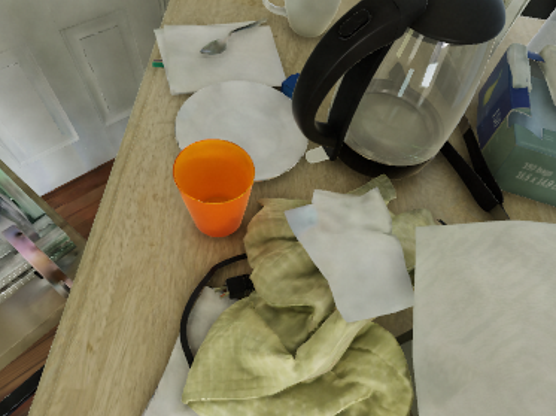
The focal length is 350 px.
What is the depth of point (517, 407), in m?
0.172
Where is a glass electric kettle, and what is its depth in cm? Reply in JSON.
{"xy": [410, 90], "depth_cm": 34.7}
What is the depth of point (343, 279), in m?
0.292
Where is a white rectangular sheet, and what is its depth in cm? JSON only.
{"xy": [541, 334], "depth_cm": 17.5}
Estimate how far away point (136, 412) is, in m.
0.319
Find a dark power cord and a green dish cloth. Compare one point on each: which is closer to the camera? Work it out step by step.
Dark power cord: at (184, 319), depth ~ 33.6 cm
Green dish cloth: at (282, 361), depth ~ 26.6 cm
Comparison: 26.6 < 33.6
Closer to the camera: green dish cloth
